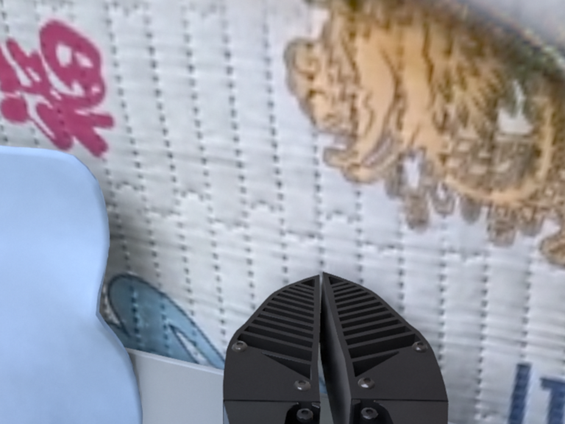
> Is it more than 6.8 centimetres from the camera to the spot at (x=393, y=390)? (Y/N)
Y
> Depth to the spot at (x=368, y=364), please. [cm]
16.2
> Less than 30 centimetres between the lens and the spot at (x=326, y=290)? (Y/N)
Y
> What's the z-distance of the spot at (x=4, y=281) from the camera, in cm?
22.0
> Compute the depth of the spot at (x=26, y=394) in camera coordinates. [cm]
23.1
